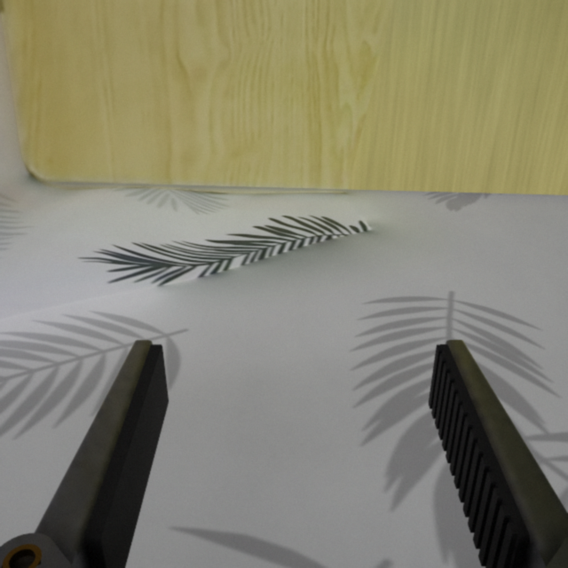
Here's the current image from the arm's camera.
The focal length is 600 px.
distance camera the point at <461, 455>
No need to be exact.
Approximately 14 cm.
Depth-wise, the point at <145, 376> or the point at <500, 481>: which comes first?
The point at <500, 481>.
Tell me the distance between the camera and the point at <512, 462>. No need to be exact.
Approximately 12 cm.
From this vantage point, how far off is the point at <117, 403>? No need to be exact.
Approximately 14 cm.
Looking at this photo, what's the depth of the point at <518, 555>? No need to be exact.
Approximately 11 cm.
depth of the point at <546, 516>
No need to be exact.
Approximately 11 cm.
